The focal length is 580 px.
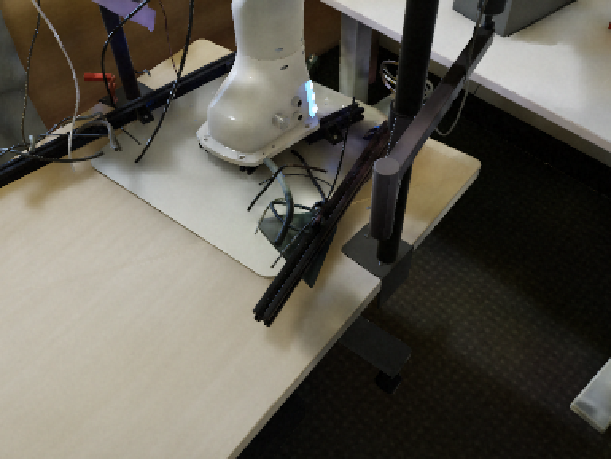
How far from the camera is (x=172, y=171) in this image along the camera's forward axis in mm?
1004

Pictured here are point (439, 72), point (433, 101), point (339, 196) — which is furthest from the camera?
point (439, 72)

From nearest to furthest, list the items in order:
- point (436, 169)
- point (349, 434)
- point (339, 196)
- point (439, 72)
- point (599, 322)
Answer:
point (339, 196) < point (436, 169) < point (349, 434) < point (599, 322) < point (439, 72)

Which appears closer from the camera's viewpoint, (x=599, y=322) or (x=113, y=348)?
(x=113, y=348)

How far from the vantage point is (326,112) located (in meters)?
1.09

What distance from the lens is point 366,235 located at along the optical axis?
0.91m

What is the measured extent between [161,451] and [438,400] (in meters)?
0.99

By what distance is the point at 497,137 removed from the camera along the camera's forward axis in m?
2.16

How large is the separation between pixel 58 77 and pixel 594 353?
157.5 centimetres

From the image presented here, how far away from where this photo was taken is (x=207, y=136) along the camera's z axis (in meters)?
1.01

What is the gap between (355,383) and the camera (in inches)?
61.59

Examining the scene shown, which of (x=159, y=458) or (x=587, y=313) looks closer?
(x=159, y=458)

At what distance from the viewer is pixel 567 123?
3.350 feet

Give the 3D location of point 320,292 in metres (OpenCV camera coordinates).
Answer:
(0.022, 0.091, 0.846)

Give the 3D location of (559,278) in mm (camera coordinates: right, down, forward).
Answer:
(750, 144, 1766)

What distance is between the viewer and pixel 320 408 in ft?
4.99

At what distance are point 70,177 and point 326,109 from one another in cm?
48.5

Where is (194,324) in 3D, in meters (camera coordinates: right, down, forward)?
(-0.156, 0.134, 0.816)

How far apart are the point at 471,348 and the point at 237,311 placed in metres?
0.99

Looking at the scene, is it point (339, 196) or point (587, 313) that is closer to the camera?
point (339, 196)

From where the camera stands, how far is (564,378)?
5.133 feet

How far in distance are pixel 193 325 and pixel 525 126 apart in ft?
5.24

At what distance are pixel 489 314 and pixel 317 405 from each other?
0.56 meters
